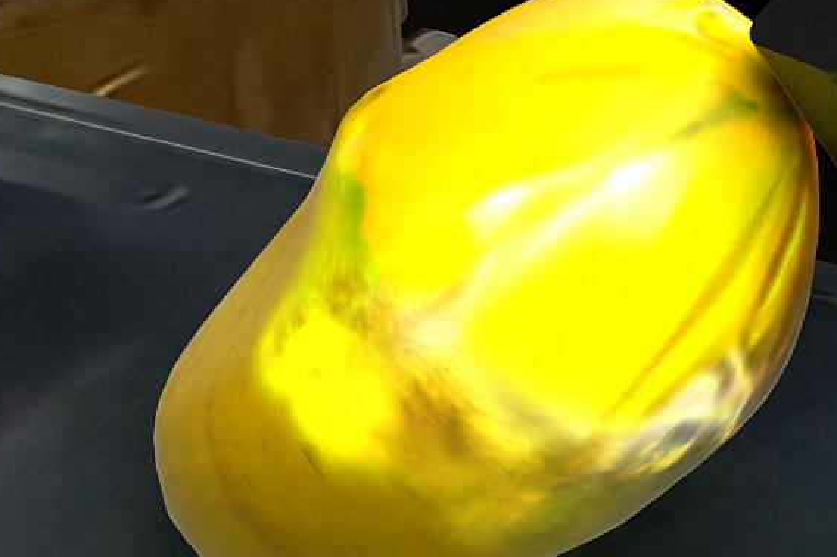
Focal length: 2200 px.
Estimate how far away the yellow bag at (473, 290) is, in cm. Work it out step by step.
Real size: about 12.1 cm
Edges: (359, 98), (614, 528)
Size in pixels = sqrt((614 - 359)^2 + (528 - 98)^2) = 500 px
Depth = focal length * real size / size in pixels = 2200 * 12.1 / 500 = 53.2 cm
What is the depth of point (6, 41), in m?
1.14
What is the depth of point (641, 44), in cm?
50.5
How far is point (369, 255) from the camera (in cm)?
50.7
